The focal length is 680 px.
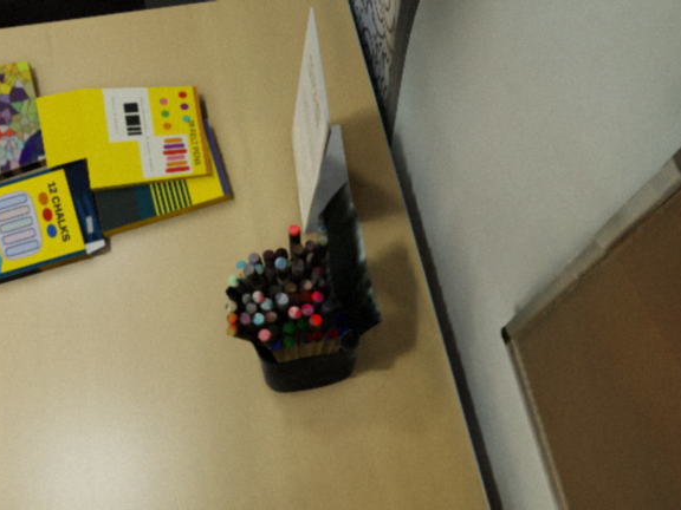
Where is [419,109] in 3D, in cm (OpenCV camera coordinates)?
(11.9, -22.2, 104.6)

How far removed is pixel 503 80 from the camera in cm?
73.2

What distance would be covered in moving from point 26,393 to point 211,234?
1.087ft

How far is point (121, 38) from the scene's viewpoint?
3.701 feet

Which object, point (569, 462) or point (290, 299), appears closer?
point (569, 462)

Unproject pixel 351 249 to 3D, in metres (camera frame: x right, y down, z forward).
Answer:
(0.013, -0.006, 0.777)

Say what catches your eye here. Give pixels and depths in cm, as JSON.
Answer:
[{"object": "sign", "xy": [320, 146], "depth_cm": 81.5}, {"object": "chalk box", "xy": [37, 217], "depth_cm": 97.2}, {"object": "yellow crayon box", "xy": [127, 214], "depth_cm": 98.2}]

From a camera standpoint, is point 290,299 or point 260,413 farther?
point 260,413

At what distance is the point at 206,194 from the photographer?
100.4 cm

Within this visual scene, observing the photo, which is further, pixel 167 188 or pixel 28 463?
pixel 167 188

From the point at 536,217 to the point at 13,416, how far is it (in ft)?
2.295

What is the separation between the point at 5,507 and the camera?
838 millimetres

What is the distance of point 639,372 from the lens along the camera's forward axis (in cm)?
53.6

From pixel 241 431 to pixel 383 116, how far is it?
1.939 feet

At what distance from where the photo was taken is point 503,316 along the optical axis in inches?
33.23

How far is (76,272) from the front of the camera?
96.4 cm

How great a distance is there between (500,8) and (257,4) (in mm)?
587

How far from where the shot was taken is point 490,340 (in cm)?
90.3
